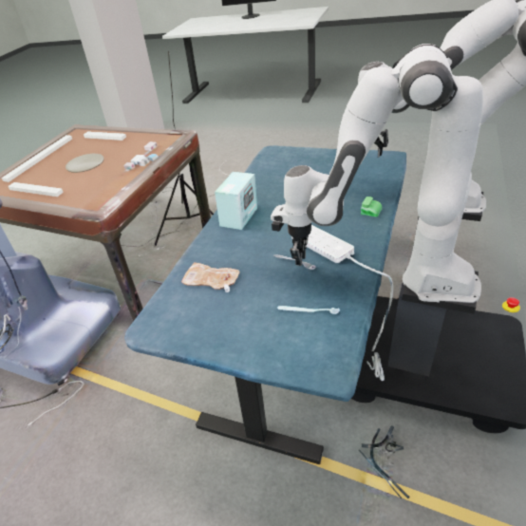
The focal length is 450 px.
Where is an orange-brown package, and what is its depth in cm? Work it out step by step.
Pixel: (209, 276)
Endpoints: (186, 273), (235, 280)
Apparent span = √((235 - 186)² + (280 - 273)²) = 49 px
Actual span ≈ 18.6 cm
Distance from the camera = focal length · actual span / apparent span = 450 · 18.6 / 49 = 170.8 cm
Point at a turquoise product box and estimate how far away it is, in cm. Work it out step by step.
Pixel: (234, 208)
Endpoints: (233, 172), (238, 228)
Apparent span = √((238 - 233)² + (228 - 172)²) = 56 px
Actual span ≈ 24.4 cm
Distance from the camera = focal length · actual span / apparent span = 450 · 24.4 / 56 = 196.1 cm
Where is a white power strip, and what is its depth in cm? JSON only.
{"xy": [327, 250], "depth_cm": 161.7}
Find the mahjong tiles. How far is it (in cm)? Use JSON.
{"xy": [7, 177], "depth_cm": 249.5}
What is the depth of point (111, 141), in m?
2.72
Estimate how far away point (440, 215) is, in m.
1.14
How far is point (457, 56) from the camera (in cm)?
134.3
